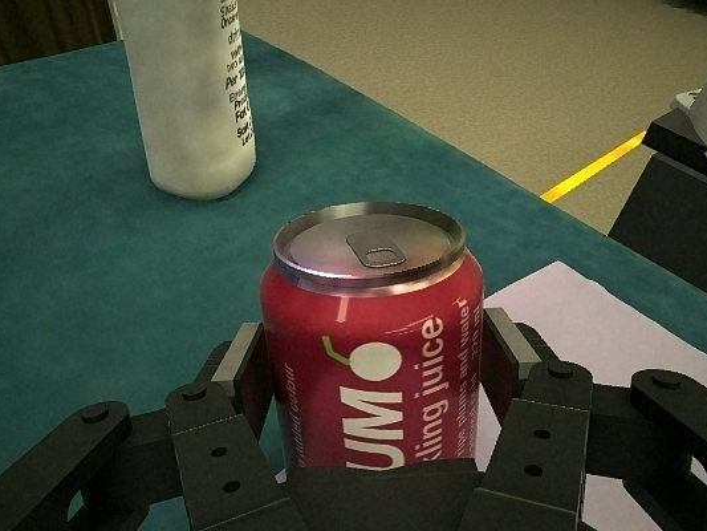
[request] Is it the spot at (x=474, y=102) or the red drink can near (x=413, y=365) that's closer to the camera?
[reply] the red drink can near (x=413, y=365)
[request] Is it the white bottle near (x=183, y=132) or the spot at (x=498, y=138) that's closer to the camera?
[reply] the white bottle near (x=183, y=132)
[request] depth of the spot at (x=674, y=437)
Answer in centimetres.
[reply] about 9.0 cm
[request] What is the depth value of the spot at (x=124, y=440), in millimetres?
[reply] about 102 mm
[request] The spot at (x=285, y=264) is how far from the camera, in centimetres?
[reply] about 12.4 cm
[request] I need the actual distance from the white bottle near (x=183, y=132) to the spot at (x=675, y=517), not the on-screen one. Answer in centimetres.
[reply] about 27.3 cm
